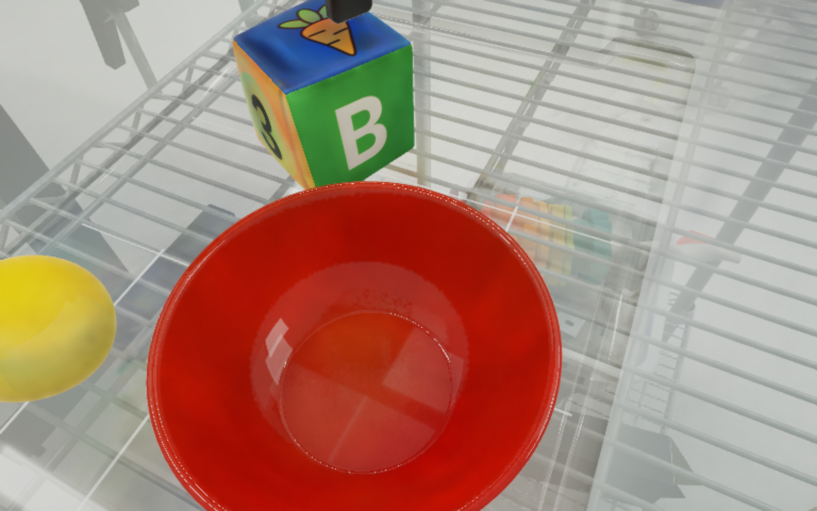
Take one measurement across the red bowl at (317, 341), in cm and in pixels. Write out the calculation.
True span ≈ 15.8 cm
Opposite edges: (150, 345), (561, 345)
Apparent span = 561 − 150 = 411 px
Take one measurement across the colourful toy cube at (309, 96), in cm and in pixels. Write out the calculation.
True span ≈ 9.9 cm
Opposite edges: (249, 112), (412, 71)
Apparent span = √((412 − 249)² + (112 − 71)²) = 168 px
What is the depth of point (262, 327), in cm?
26.8
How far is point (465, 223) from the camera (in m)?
0.26
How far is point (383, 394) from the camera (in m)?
0.26
